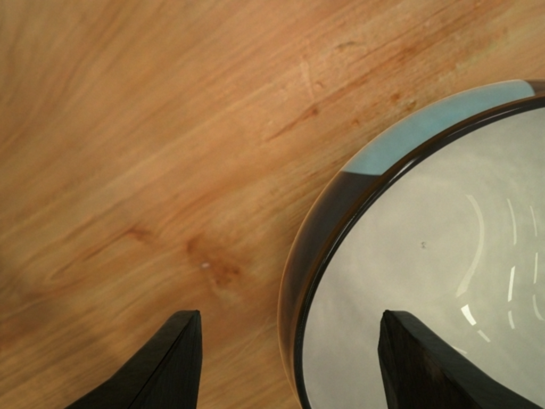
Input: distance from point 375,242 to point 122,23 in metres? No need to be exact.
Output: 0.11 m
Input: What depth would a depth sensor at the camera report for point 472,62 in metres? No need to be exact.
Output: 0.13 m
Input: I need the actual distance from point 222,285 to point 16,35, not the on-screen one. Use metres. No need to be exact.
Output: 0.11 m
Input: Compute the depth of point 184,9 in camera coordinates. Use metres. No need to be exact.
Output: 0.11 m
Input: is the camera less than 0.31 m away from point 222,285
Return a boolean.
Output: true
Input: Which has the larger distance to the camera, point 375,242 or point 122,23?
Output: point 375,242
